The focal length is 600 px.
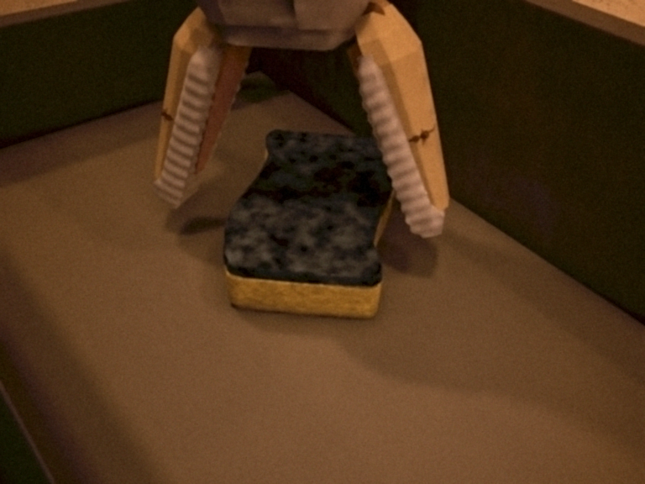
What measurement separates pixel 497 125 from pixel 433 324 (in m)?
0.105

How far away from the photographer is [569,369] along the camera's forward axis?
10.15 inches

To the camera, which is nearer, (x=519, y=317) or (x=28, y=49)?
(x=519, y=317)

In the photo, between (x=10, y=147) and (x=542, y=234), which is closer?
(x=542, y=234)

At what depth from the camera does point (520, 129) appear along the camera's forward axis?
0.290 m

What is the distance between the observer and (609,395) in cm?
24.9

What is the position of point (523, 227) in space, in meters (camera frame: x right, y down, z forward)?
(0.104, -0.008, 0.312)

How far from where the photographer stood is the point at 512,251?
31.3 cm

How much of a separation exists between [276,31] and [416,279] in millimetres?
132

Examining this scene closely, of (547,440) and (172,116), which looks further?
(172,116)

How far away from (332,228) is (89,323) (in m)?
0.115

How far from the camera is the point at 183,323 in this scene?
10.49 inches

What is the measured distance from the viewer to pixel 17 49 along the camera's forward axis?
1.101 ft

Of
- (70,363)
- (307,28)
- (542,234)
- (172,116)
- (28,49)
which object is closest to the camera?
(307,28)

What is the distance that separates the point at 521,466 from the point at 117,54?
1.051ft

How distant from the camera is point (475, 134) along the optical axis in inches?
12.30

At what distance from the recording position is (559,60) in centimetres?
26.0

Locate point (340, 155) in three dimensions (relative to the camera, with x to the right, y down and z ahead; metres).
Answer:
(0.010, -0.046, 0.321)

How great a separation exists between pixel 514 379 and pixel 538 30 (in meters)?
0.150

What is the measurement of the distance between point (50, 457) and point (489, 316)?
0.622 ft

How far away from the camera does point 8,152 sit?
358 millimetres

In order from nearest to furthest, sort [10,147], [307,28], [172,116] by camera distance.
[307,28], [172,116], [10,147]

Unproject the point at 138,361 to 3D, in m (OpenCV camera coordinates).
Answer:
(-0.076, 0.049, 0.250)
